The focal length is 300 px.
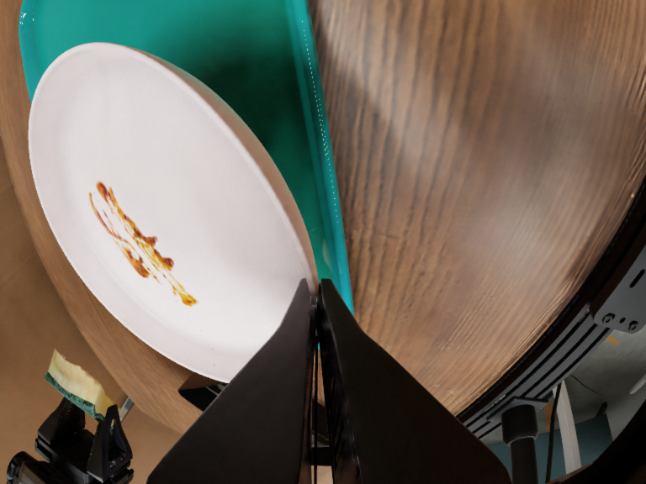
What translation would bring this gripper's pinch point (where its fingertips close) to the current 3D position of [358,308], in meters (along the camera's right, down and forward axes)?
(0.031, 0.036, 0.130)

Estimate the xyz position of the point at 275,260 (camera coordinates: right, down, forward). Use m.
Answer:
(-0.018, 0.007, 0.110)

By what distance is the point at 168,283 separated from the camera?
14.9 cm

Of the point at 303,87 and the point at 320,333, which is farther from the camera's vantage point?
the point at 303,87

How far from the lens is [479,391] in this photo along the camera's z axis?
262mm

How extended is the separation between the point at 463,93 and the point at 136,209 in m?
0.173

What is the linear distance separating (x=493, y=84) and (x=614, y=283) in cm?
14.9

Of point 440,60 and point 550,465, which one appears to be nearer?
point 440,60

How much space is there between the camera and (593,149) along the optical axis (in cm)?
11.9

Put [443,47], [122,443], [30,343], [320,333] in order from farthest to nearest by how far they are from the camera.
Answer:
[30,343] > [122,443] > [443,47] > [320,333]

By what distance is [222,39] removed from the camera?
139 mm

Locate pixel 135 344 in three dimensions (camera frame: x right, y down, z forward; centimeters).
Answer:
(-31.9, 17.4, 41.9)

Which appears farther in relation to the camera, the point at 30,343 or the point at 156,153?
the point at 30,343

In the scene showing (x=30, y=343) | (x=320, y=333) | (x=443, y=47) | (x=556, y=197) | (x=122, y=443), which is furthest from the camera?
(x=30, y=343)

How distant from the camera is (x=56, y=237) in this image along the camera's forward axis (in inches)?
5.51

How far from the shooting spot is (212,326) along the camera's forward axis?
0.522 ft

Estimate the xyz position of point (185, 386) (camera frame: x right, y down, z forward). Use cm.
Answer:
(-18.9, 19.9, 34.6)

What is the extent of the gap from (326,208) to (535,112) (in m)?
0.133

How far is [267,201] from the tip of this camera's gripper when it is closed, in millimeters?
35

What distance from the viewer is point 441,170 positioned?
15.7cm

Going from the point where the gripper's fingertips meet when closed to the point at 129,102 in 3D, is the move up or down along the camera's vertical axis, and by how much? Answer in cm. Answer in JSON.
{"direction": "up", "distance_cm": 7.0}

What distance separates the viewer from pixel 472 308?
0.205 metres

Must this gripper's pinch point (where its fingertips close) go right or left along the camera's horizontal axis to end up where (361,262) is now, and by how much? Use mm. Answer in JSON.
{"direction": "right", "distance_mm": 29}

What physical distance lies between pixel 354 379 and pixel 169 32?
21.1 cm

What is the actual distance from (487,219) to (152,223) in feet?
0.609

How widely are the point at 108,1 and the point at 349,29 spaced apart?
0.188m

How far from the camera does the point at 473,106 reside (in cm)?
13.3
